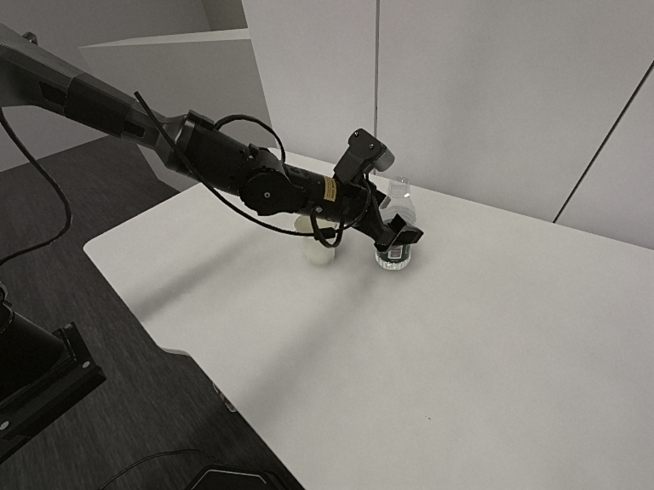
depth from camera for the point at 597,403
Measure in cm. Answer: I'd estimate 29.6cm.
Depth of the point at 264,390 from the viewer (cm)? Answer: 34.3cm from the camera.
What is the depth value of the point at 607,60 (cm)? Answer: I'd say 36.4cm.
